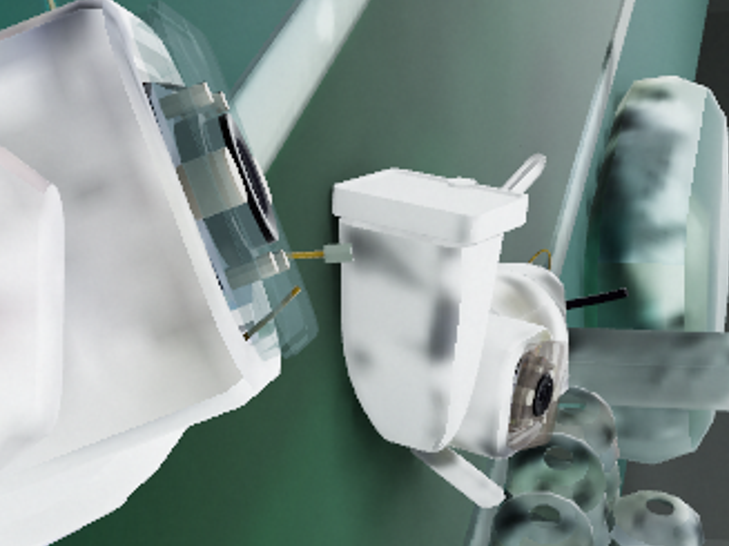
the point at [389, 30] depth estimate: 86 cm
the point at [585, 72] / the point at [353, 293] distance: 81 cm
the point at [598, 12] distance from the point at [389, 30]: 79 cm
closer to camera (the point at [598, 12] vs the point at [451, 420]): the point at [451, 420]
the point at [353, 293] z-depth: 77 cm
measured depth of the point at [199, 3]: 60 cm
the point at [596, 3] camera range: 159 cm
